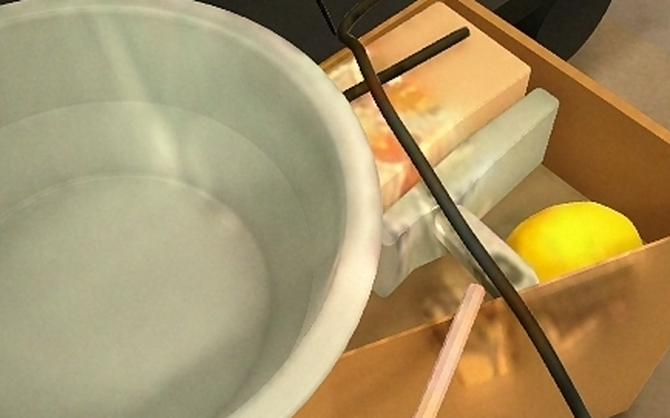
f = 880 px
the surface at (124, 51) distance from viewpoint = 0.420 m
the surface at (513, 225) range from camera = 0.521 m
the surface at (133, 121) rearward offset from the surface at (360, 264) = 0.116 m
